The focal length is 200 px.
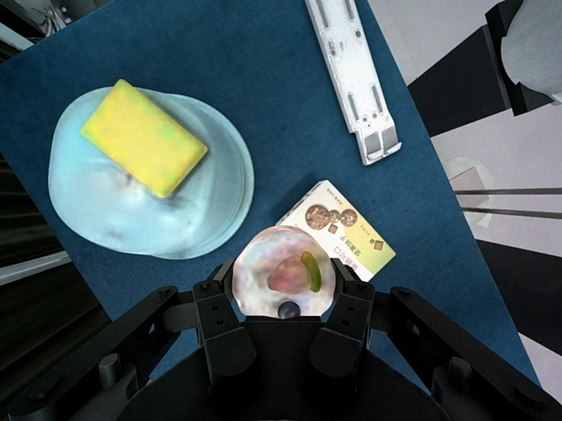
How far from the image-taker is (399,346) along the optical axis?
3.64 inches

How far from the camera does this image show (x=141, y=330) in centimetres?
7.8

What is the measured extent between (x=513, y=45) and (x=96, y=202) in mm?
601

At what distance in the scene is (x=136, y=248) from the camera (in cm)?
22.2

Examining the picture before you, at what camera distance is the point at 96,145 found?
0.200 meters

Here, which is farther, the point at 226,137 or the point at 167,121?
the point at 226,137

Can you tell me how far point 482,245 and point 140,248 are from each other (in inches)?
33.51

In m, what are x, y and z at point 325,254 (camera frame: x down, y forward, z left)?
(0.028, 0.127, -0.028)

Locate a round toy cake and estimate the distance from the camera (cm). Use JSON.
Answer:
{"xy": [301, 265], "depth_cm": 11.5}

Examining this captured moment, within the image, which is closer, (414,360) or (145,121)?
(414,360)

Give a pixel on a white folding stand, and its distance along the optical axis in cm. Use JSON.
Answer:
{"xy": [375, 142], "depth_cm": 30.6}

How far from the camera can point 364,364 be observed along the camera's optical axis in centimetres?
6.1

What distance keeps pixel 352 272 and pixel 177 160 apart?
0.631 ft

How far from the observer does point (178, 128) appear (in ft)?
0.665

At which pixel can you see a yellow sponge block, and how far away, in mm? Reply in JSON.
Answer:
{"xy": [171, 152], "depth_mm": 204}

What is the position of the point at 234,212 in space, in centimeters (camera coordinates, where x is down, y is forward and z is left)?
(0.3, 29.9, 7.0)

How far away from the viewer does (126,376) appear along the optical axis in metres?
0.064

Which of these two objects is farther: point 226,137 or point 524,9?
point 524,9

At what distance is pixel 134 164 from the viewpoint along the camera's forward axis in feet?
0.667
